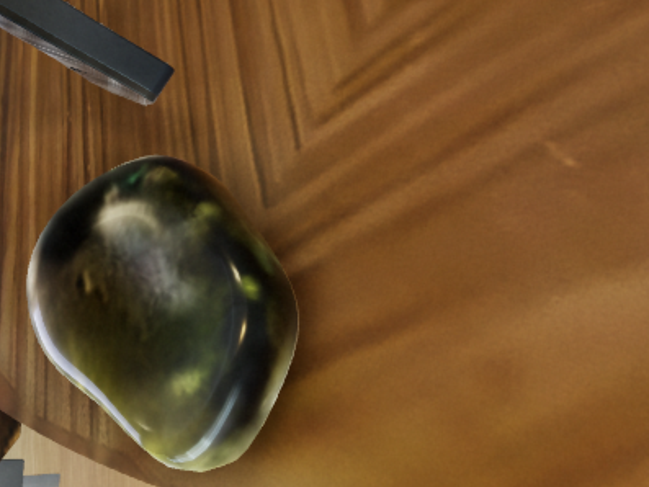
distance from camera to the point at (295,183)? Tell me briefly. 126 millimeters.
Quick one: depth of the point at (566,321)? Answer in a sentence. It's roughly 97 millimeters from the lens.
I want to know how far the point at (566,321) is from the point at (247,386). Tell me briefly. Around 52 millimeters.
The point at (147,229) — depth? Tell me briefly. Somewhere near 114 millimeters.
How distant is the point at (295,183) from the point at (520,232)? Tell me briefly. Somewhere around 46 millimeters.
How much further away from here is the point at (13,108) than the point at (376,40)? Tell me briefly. Something like 61 millimeters.
